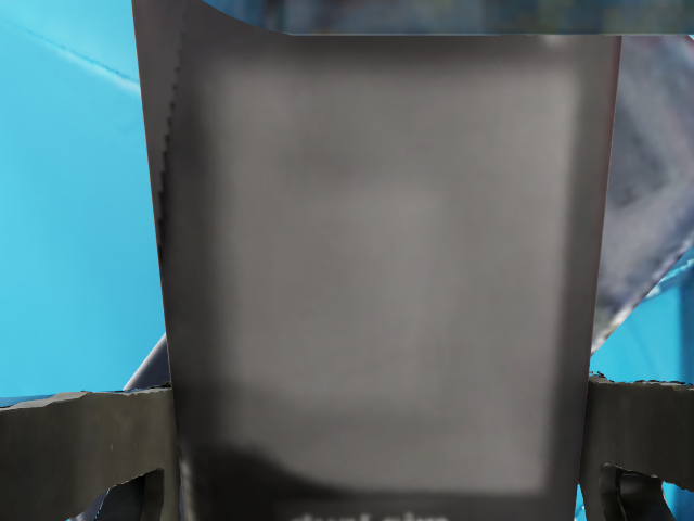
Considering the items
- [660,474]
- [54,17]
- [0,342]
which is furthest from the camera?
[0,342]

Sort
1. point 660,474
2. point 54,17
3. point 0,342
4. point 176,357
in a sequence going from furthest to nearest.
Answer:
point 0,342
point 54,17
point 176,357
point 660,474

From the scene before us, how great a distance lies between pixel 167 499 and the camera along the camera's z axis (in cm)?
9.7

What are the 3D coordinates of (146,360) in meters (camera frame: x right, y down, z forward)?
(-0.036, 0.018, 0.142)

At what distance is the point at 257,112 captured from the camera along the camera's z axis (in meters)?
0.090

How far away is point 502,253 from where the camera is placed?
9.4 centimetres

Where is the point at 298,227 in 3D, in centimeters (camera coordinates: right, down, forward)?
(-0.6, -0.4, 9.4)

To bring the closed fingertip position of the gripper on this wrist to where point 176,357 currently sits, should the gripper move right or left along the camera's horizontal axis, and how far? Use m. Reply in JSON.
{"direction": "left", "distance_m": 0.026}

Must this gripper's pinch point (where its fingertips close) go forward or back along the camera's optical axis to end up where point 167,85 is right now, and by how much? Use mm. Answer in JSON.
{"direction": "back", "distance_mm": 19}

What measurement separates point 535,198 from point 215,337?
0.139 feet

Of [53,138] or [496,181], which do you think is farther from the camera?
[53,138]

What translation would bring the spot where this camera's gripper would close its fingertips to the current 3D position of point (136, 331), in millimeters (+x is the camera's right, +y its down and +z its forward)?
(-56, -5, 85)

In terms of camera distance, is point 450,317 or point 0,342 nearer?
point 450,317

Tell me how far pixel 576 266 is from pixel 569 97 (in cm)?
2.0

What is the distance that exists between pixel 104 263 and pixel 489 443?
0.118 meters

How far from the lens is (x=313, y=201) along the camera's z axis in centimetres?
9.3

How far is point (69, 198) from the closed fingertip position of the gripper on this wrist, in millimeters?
110

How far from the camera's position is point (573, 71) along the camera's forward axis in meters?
0.088

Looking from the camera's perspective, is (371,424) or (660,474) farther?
(371,424)

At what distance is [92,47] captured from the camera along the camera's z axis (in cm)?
17.5

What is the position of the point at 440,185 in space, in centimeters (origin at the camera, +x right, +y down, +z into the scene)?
(1.1, -0.9, 9.2)

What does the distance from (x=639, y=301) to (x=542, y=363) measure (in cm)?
4.4

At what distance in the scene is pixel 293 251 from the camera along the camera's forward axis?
0.310 feet

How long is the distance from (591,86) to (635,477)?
4.7 cm

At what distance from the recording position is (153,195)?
0.093 metres

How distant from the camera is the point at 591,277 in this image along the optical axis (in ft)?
0.313

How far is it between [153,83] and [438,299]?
42 mm
